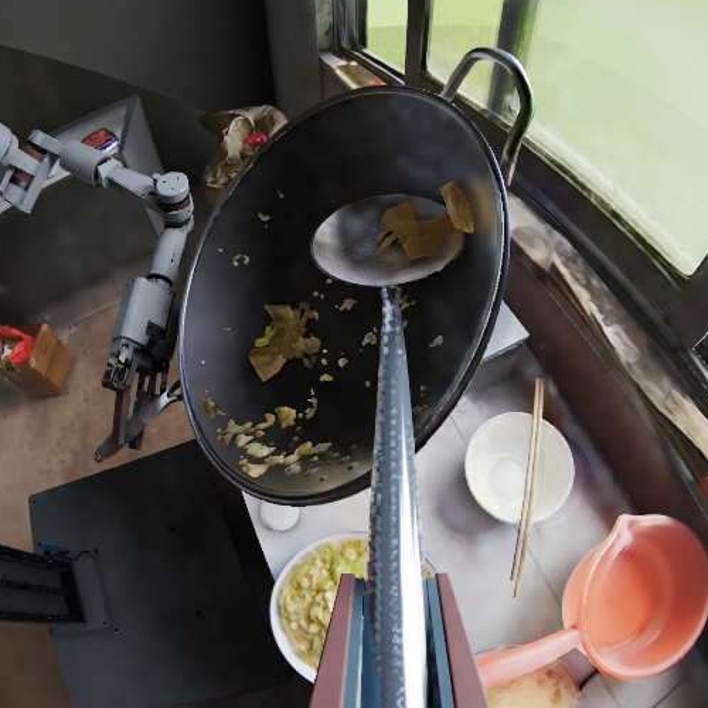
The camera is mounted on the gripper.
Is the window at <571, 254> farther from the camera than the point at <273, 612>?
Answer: Yes.
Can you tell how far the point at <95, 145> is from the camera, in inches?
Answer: Depth: 41.7 inches.
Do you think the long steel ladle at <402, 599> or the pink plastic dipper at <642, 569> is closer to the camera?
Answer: The long steel ladle is closer to the camera.
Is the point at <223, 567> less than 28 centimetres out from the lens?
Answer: No.
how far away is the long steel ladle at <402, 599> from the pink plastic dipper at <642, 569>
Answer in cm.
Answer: Estimated: 47.5 centimetres.
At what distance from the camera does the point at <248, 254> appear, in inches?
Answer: 17.3 inches from the camera.
